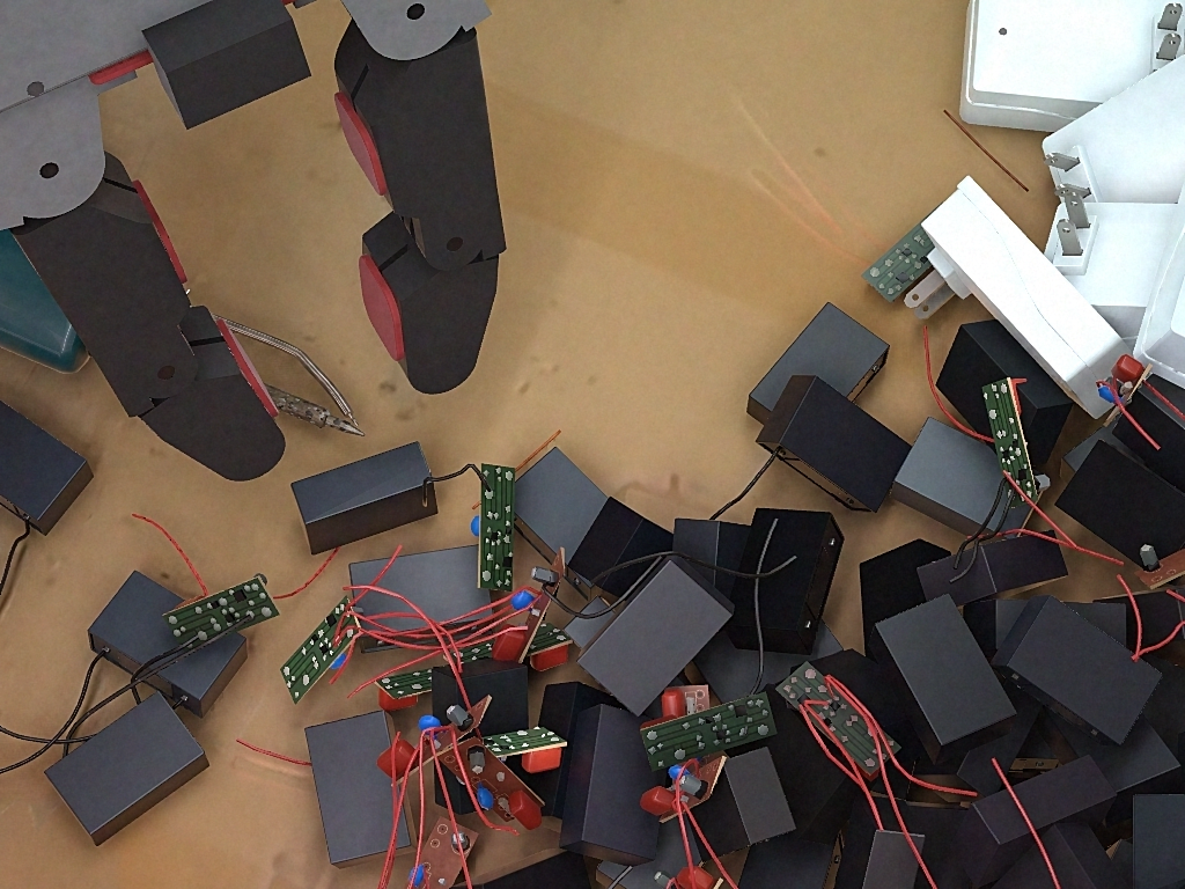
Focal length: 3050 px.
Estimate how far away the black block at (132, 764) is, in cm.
101.7
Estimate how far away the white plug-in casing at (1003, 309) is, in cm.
107.4
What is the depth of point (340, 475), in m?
1.06
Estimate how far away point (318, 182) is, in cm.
113.8
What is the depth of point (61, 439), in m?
1.10
